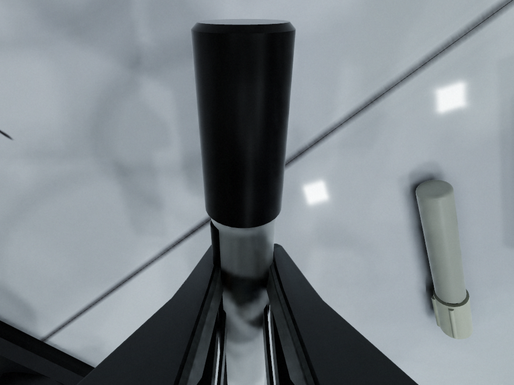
### From the wrist camera view, is the cream marker at (443, 231) on the gripper's left side?
no

### 30 mm forward along the gripper axis — would that still leave it short of the cream marker at (443, 231)?
yes

